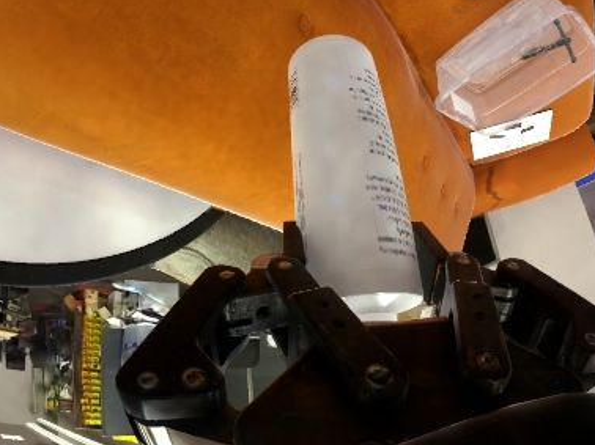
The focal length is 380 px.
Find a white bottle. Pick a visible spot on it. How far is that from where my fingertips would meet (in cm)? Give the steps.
Where the fingertips would meet: pixel (350, 240), depth ≈ 17.0 cm
White bottle: pixel (359, 143), depth ≈ 15.4 cm
Ahead = object depth - fingertip depth = 15.4 - 17.0 = -1.6 cm
Right of the fingertips ≈ 0.2 cm
Down from the fingertips ≈ -4.2 cm
Distance = sqrt(ahead^2 + right^2 + down^2) = sqrt((-1.6)^2 + 0.2^2 + (-4.2)^2) = 4.5 cm
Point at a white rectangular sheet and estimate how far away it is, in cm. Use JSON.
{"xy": [542, 129], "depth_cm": 112.1}
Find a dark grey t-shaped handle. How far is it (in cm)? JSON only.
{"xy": [561, 43], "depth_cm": 72.4}
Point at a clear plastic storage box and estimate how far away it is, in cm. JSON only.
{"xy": [495, 73], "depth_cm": 89.7}
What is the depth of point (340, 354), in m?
0.07
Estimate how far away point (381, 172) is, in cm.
15.0
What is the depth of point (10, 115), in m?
0.31
